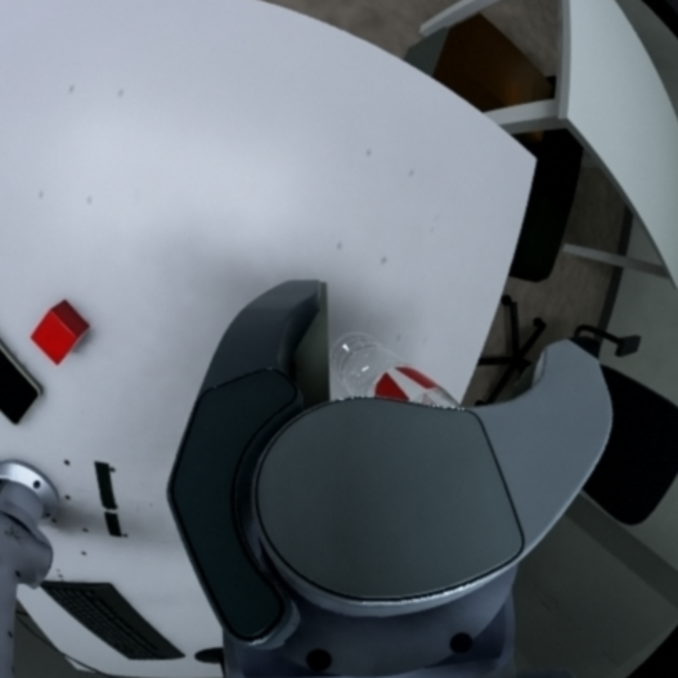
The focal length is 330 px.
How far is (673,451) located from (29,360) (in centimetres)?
141.9

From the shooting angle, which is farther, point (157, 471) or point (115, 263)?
point (157, 471)

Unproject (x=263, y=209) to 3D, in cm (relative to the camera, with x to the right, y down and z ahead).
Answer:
(-7.4, -12.7, 30.5)

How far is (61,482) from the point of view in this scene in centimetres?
30.1

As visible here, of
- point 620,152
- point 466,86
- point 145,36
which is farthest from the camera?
point 466,86

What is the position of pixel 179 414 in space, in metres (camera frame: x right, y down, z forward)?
(-0.181, 0.086, 0.341)

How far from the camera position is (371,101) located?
0.30m

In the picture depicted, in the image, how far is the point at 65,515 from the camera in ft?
1.03

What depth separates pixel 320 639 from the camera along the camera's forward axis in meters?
0.04

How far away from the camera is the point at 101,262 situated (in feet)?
0.85

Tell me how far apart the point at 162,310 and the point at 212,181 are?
5.32 inches

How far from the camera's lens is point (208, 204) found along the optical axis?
283mm

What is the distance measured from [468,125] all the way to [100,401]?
561mm

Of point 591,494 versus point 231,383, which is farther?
point 591,494

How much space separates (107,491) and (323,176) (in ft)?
1.54

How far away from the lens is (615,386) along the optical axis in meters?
0.85

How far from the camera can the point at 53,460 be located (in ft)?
0.95
